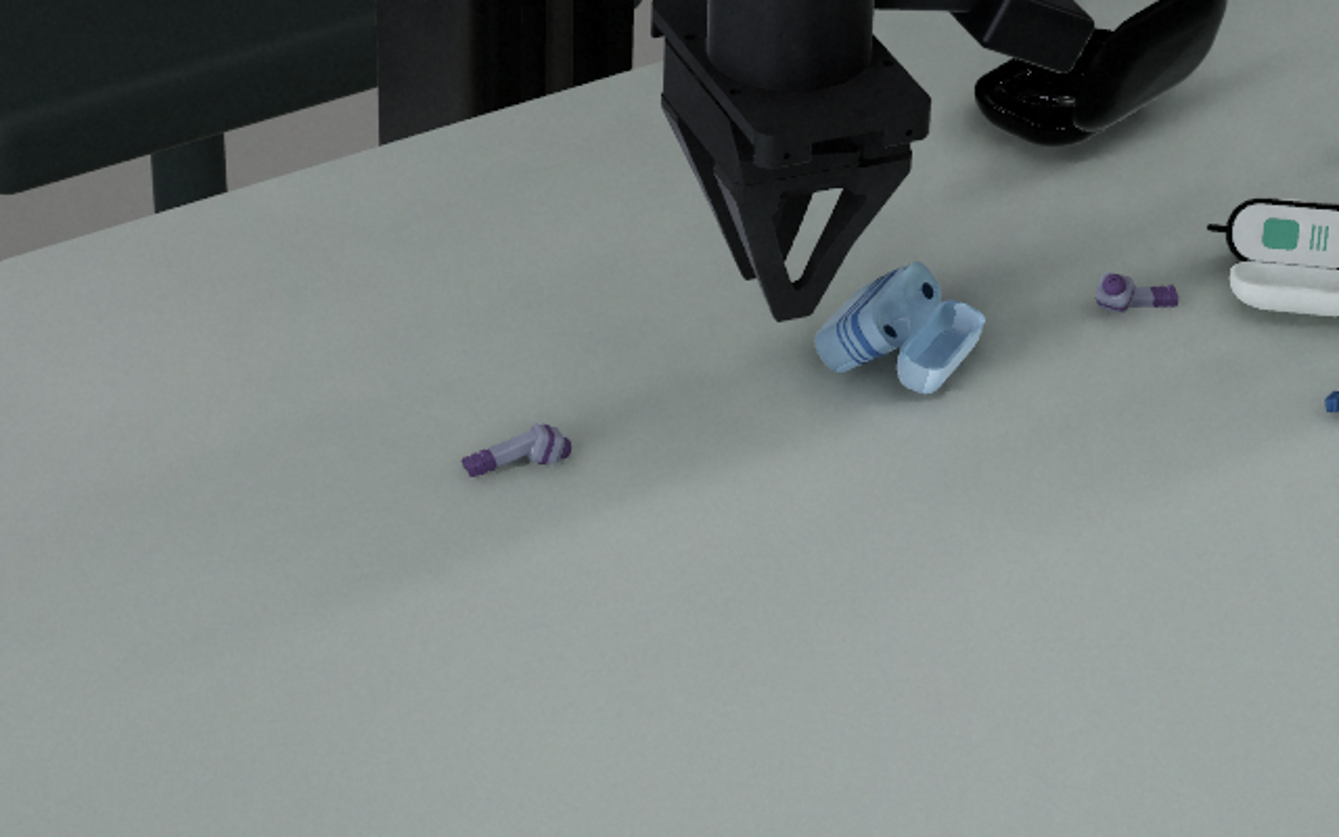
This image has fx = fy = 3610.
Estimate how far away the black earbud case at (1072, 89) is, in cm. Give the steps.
Actual span ≈ 10.3 cm
Endpoints: (990, 123), (1217, 32)
Apparent span = sqrt((1217 - 990)^2 + (123 - 32)^2) = 245 px
Distance from the camera = focal length * actual span / apparent span = 3610 * 10.3 / 245 = 151.8 cm
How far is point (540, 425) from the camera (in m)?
1.333
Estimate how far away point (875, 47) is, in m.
1.249
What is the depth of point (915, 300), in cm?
138.9
